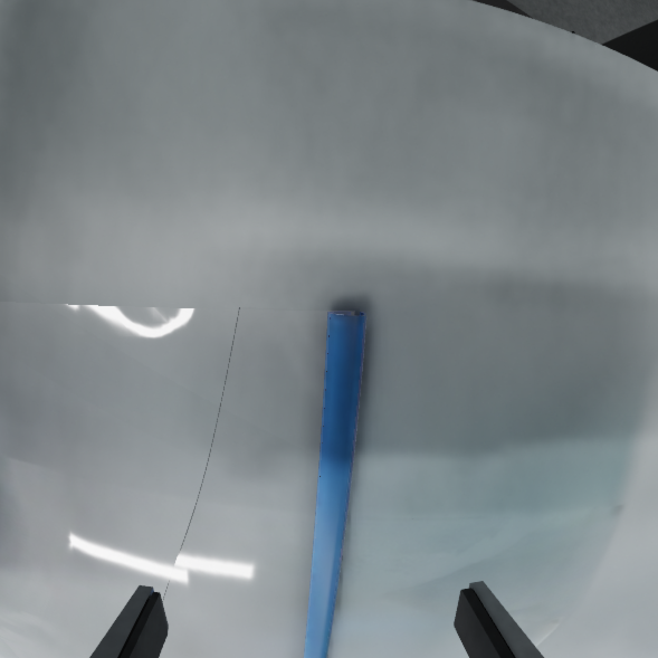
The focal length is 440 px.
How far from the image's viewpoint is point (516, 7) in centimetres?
72.4

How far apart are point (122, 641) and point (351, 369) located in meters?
0.108

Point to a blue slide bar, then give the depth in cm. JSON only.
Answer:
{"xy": [334, 438], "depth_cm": 15.6}

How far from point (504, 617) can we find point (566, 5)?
121.7 centimetres

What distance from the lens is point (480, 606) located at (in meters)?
0.094

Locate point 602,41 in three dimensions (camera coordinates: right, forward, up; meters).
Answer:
(0.705, 0.787, 0.702)

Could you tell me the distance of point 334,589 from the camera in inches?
6.97

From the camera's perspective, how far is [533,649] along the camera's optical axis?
0.073m

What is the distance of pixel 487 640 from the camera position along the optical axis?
0.266 feet

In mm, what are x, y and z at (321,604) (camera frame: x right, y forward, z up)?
(-2, 181, -131)

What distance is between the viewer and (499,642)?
78 mm

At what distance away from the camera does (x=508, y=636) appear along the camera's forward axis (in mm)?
80

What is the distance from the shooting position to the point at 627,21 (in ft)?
2.523

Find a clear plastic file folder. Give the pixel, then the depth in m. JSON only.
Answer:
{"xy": [181, 465], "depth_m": 0.150}
